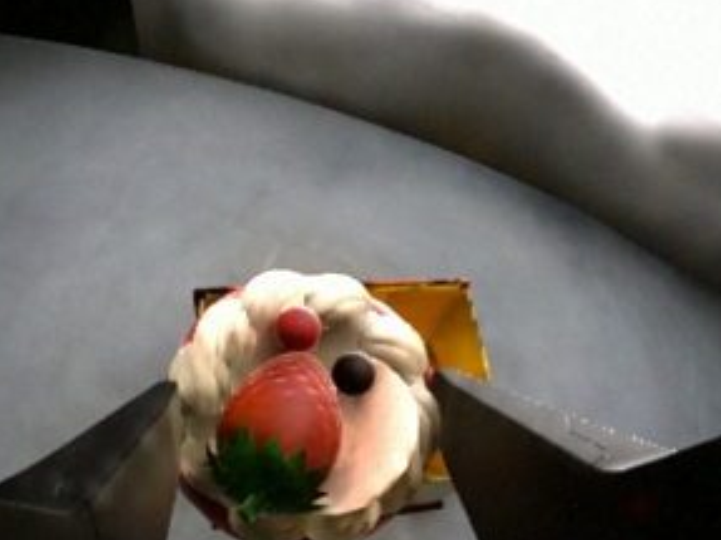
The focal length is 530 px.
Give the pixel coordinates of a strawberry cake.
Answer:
(262, 465)

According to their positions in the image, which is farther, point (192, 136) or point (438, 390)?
point (192, 136)

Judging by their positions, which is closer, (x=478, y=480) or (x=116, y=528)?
(x=116, y=528)

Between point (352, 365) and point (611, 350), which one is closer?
point (352, 365)

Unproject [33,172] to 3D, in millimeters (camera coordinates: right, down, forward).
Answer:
(-271, -88, 377)

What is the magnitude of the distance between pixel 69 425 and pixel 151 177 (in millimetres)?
209

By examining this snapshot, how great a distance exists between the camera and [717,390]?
38.5cm

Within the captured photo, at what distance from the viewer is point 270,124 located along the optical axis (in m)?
0.447

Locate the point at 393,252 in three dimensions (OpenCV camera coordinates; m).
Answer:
(0.024, -0.013, 0.392)

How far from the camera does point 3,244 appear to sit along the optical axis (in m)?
0.335

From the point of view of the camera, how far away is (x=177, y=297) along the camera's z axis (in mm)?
339

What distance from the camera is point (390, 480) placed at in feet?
0.282

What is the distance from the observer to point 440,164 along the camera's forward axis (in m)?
0.455

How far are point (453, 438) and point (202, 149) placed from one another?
1.238 feet

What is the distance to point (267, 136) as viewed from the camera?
438mm

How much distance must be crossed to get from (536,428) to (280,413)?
0.040 metres

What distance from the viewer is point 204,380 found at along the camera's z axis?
0.096 m

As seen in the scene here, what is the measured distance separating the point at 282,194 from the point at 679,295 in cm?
36.9
